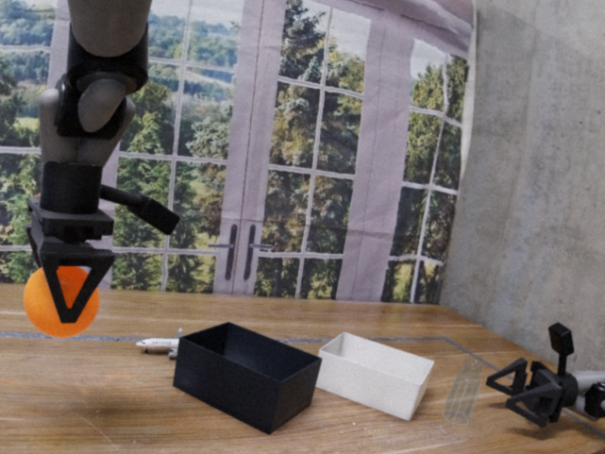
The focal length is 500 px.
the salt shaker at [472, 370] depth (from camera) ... 683 millimeters.
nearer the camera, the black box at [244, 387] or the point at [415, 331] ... The black box at [244, 387].
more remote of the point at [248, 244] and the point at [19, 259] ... The point at [248, 244].
